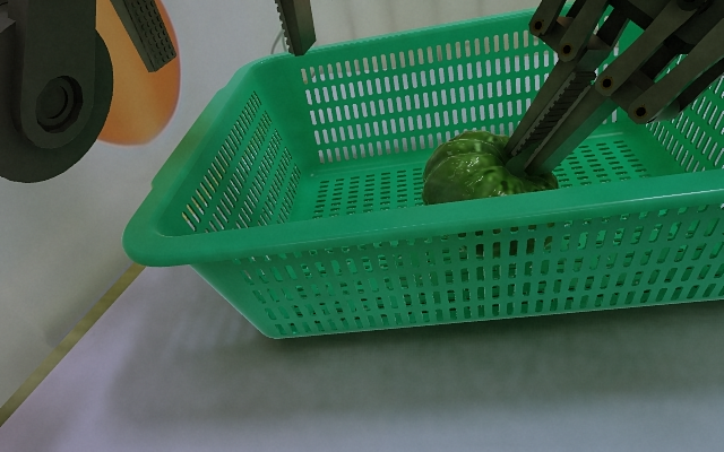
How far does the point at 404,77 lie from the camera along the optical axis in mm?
612

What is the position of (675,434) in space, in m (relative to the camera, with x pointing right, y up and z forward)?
(0.135, -0.090, 0.216)

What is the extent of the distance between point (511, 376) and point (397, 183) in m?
0.199

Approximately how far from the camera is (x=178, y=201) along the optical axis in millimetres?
258

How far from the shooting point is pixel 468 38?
1.285 feet

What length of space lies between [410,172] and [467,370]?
201mm

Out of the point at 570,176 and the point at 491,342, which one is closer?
the point at 491,342

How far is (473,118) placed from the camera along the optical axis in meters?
0.490

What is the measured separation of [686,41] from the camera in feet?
0.669

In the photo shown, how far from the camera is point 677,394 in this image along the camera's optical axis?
23.0cm

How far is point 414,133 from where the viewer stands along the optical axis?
426 mm

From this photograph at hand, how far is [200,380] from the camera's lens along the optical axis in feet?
0.949

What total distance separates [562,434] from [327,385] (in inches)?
4.64

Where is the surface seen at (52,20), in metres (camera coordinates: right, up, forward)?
(-0.096, 0.064, 0.155)

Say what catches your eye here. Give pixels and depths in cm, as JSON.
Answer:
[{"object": "green plastic basket", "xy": [679, 188], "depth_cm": 18.2}]

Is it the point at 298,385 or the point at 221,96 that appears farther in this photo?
the point at 221,96

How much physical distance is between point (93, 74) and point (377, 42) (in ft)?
0.856

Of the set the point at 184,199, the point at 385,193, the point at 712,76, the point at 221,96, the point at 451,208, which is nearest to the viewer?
the point at 451,208
